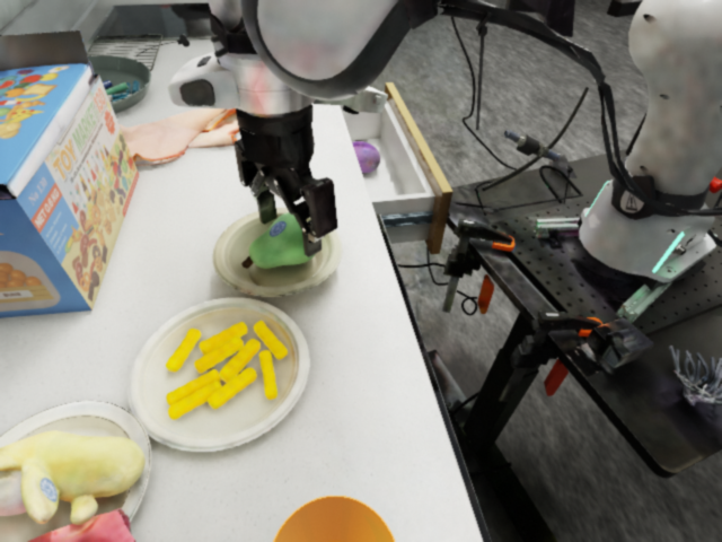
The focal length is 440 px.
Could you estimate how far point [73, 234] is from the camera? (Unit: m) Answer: 0.493 m
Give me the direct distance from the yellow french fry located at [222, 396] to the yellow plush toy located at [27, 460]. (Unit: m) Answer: 0.153 m
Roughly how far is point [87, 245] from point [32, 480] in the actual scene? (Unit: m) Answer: 0.283 m
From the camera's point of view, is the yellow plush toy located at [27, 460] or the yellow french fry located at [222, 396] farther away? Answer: the yellow french fry
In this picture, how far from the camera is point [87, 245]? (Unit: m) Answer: 0.521 m
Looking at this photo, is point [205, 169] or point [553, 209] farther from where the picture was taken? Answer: point [553, 209]
